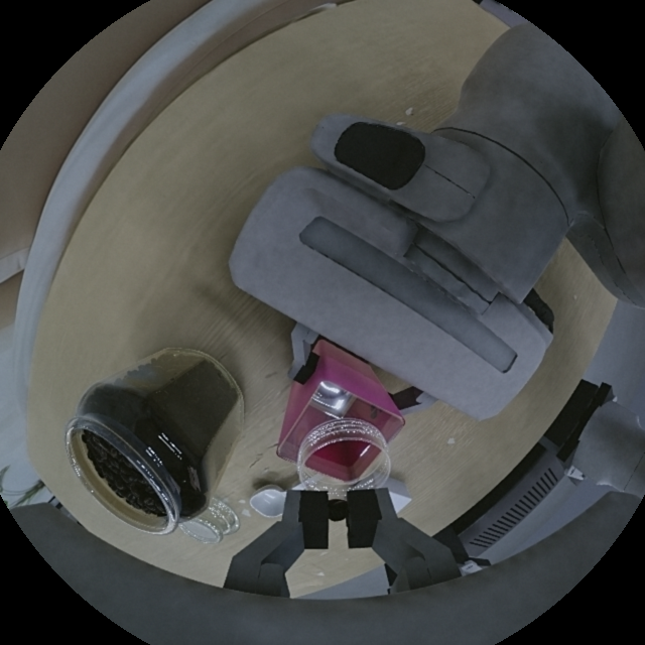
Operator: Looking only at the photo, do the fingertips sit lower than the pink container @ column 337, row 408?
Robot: Yep.
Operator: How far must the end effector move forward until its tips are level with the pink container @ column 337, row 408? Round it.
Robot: Close to 0.04 m.
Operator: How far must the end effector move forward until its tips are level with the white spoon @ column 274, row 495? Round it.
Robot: Close to 0.15 m.
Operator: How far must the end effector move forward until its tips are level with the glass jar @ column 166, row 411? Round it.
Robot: Close to 0.04 m.
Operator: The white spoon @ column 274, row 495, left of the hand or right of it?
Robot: left
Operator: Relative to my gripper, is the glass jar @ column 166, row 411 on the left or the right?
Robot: Easy: left.
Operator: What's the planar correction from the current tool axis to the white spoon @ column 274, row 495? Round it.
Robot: Go 0.06 m to the left and 0.16 m down.
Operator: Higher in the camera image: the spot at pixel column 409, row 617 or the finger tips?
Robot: In the camera image, the finger tips appear higher than the spot at pixel column 409, row 617.
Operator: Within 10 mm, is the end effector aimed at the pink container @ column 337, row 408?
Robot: Nope.
